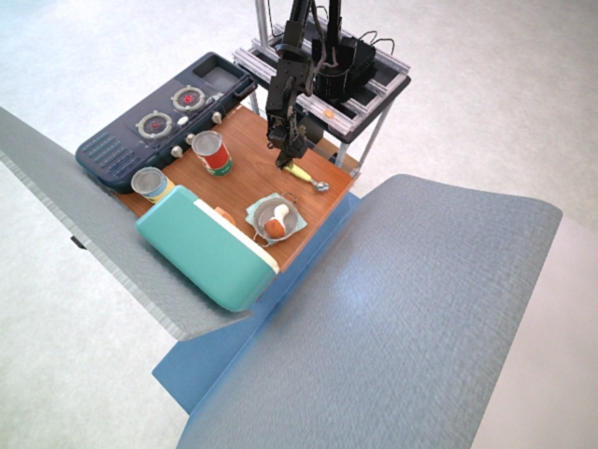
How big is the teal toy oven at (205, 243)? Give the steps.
Actual span ≈ 22.3 cm
Edge pixels: (158, 201), (260, 293)
Span in the image = √((260 − 158)² + (293 − 201)²) = 137 px
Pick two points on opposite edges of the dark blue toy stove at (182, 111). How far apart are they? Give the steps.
Actual span ≈ 47.0 cm
Edge pixels: (94, 177), (241, 68)
Span in the image = √((241 − 94)² + (177 − 68)²) = 183 px
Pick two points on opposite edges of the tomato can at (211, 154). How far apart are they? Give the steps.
Actual span ≈ 6.6 cm
Edge pixels: (201, 161), (225, 145)
Span in the image = √((225 − 201)² + (161 − 145)²) = 29 px
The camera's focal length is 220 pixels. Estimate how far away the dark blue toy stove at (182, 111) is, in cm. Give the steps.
Depth = focal length × actual span / span in the image = 220 × 47.0 / 183 = 56.5 cm
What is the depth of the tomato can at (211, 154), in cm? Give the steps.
Depth = focal length × actual span / span in the image = 220 × 6.6 / 29 = 50.1 cm
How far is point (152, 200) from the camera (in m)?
0.50
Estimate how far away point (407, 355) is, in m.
0.31
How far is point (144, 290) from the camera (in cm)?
22.0
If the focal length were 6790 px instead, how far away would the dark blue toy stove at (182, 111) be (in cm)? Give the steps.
Depth = focal length × actual span / span in the image = 6790 × 47.0 / 183 = 1743.9 cm
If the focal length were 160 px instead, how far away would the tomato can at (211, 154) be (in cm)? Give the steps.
Depth = focal length × actual span / span in the image = 160 × 6.6 / 29 = 36.4 cm
